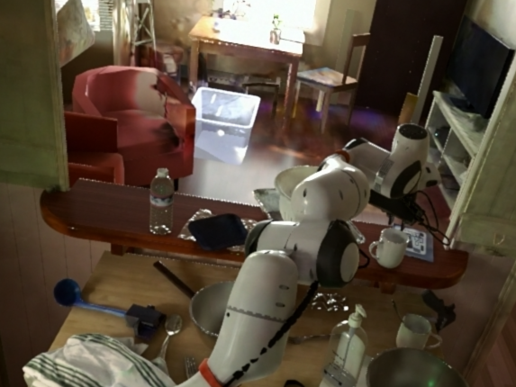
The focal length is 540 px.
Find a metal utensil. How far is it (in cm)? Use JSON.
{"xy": [173, 320], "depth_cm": 149.9}
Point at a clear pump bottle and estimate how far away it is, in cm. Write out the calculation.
Location: (343, 373)
Edge pixels: (328, 343), (365, 353)
Apparent span = sqrt((365 - 328)^2 + (353 - 343)^2) = 38 px
Physical span ≈ 9.6 cm
Distance = focal length * physical span / apparent span = 540 * 9.6 / 38 = 136.4 cm
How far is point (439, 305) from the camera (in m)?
1.657
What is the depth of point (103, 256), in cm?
169.1
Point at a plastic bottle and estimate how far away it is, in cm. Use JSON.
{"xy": [162, 193], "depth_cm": 148.3}
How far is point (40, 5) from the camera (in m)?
1.376
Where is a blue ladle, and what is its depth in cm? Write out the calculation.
Location: (71, 293)
Edge pixels: (53, 292), (160, 326)
Apparent span = sqrt((160 - 53)^2 + (326 - 292)^2) = 112 px
Physical span ≈ 31.1 cm
Distance = focal length * physical span / apparent span = 540 * 31.1 / 112 = 149.9 cm
